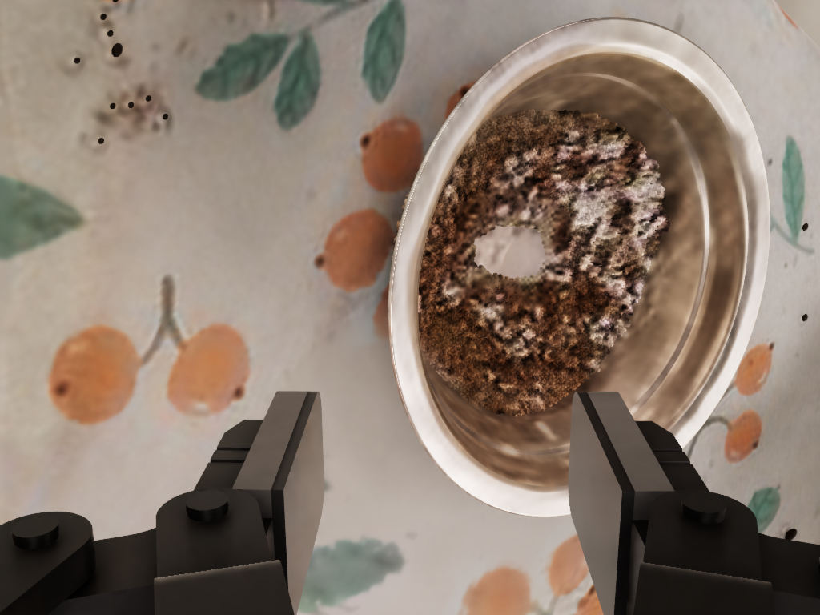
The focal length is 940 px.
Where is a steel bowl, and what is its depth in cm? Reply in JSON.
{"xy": [701, 339], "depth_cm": 28.9}
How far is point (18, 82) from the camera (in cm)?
20.5
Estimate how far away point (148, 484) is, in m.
0.24
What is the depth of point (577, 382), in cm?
29.4
